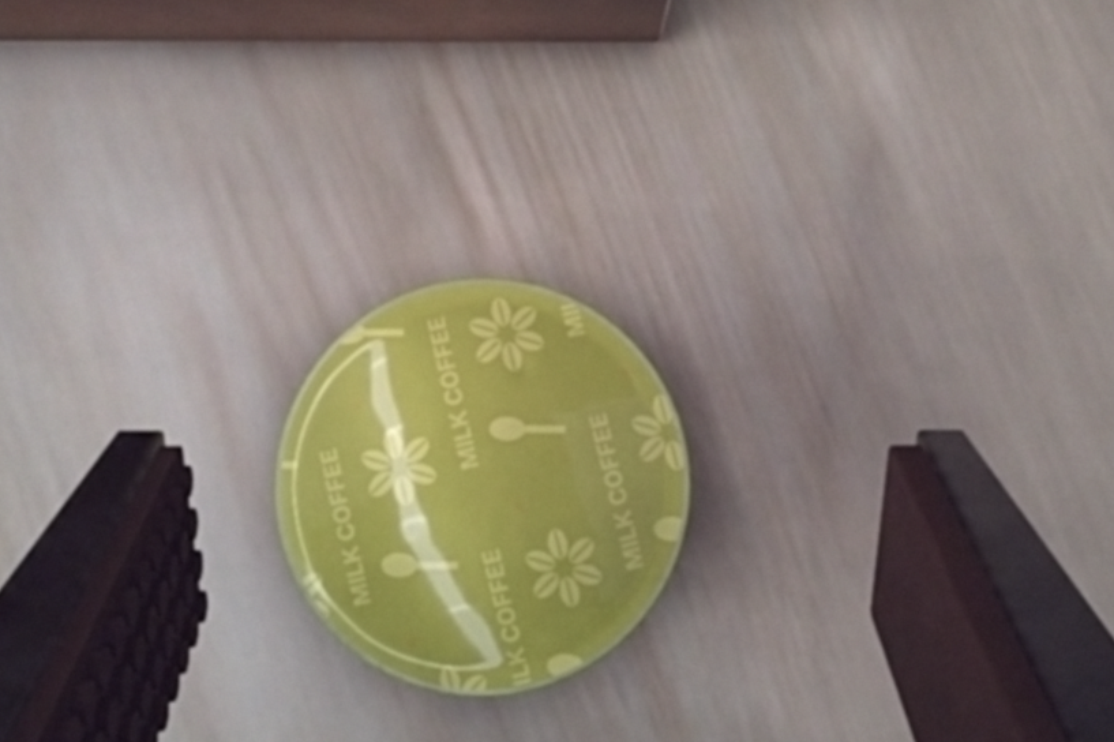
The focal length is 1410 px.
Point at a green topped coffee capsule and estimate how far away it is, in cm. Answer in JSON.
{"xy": [423, 460], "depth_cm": 18.1}
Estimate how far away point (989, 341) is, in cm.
22.0
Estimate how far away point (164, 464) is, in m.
0.13
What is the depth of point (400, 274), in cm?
22.2
